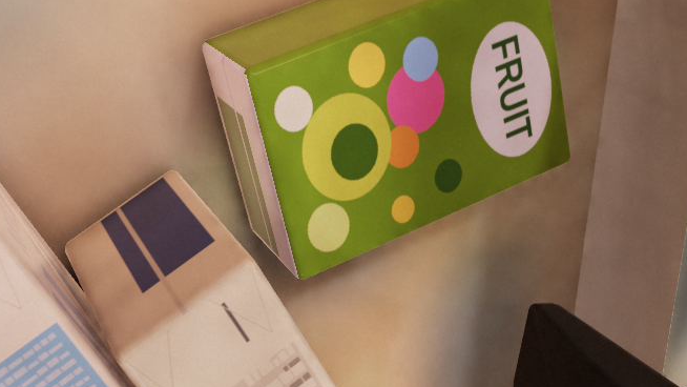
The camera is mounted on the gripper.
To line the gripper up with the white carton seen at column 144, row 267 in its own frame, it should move 1 in to the left and 3 in down.
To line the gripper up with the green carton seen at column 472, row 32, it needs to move 3 in to the right.
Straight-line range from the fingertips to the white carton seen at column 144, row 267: 5 in.
